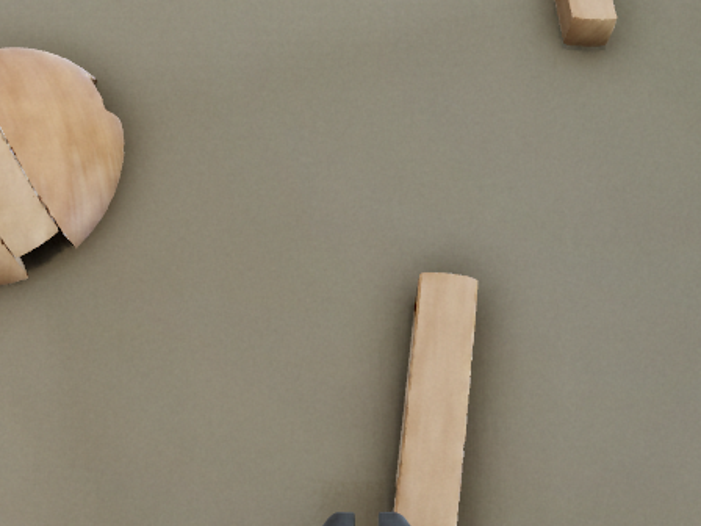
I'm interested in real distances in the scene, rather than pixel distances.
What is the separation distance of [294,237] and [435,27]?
6.3cm

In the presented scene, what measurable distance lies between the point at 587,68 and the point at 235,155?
85 mm

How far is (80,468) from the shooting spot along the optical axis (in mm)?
147

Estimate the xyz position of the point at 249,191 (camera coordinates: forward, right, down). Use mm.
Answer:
(167, -22, -15)

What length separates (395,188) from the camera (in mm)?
168

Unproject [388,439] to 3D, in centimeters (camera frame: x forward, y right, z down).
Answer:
(15.0, 0.7, 3.4)

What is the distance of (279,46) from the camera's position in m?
0.180

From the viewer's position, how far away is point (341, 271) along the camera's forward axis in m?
0.161

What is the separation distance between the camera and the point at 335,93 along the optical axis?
0.176m

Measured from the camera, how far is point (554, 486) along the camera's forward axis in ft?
0.481

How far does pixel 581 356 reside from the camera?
15.5cm

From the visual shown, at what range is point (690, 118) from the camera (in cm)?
17.4
